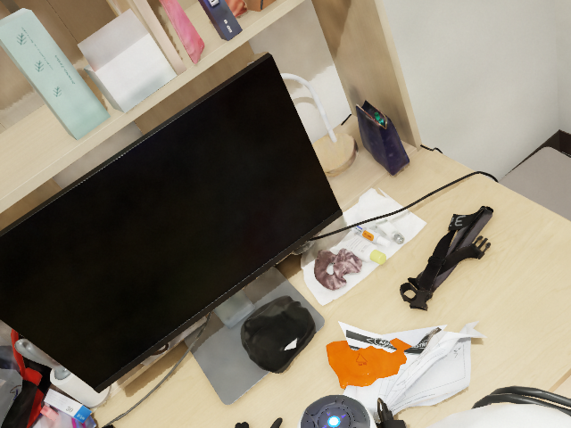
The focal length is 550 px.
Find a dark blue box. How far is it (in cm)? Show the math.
Location: (216, 15)
Opposite edges: (211, 21), (230, 9)
Apparent size = sqrt((230 - 211)^2 + (21 - 9)^2) = 22 px
True size: about 3.7 cm
Depth = focal length * true size / apparent size = 550 * 3.7 / 22 = 92.5 cm
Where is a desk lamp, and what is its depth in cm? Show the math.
Location: (345, 149)
Opposite edges: (306, 80), (346, 170)
Apparent size = sqrt((346 - 306)^2 + (170 - 80)^2) = 98 px
True size: about 23.2 cm
Depth = focal length * true size / apparent size = 550 * 23.2 / 98 = 130.2 cm
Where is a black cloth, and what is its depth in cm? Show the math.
Location: (279, 347)
Opposite edges: (251, 360), (301, 304)
Apparent size = sqrt((301 - 251)^2 + (360 - 304)^2) = 75 px
True size: about 14.0 cm
Depth = focal length * true size / apparent size = 550 * 14.0 / 75 = 102.7 cm
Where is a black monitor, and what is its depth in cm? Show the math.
Location: (216, 183)
Opposite edges: (53, 359), (326, 177)
Apparent size = sqrt((326 - 53)^2 + (359 - 177)^2) = 328 px
True size: about 53.4 cm
Depth = focal length * true size / apparent size = 550 * 53.4 / 328 = 89.5 cm
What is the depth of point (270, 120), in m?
0.844
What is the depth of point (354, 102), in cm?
140.4
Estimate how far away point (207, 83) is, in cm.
118.9
